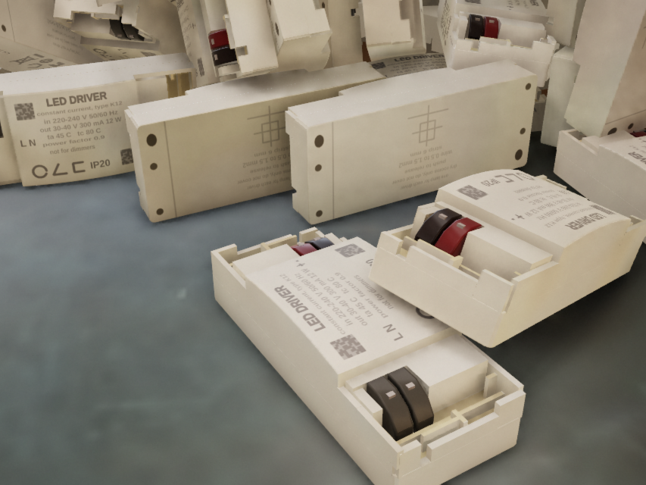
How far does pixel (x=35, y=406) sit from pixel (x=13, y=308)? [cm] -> About 5 centimetres.
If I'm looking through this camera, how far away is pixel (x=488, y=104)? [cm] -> About 29 centimetres.
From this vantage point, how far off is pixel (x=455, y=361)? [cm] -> About 20 centimetres.
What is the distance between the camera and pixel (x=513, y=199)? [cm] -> About 22 centimetres.
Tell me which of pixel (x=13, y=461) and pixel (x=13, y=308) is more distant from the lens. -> Pixel (x=13, y=308).
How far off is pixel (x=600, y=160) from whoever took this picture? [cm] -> About 29 centimetres.
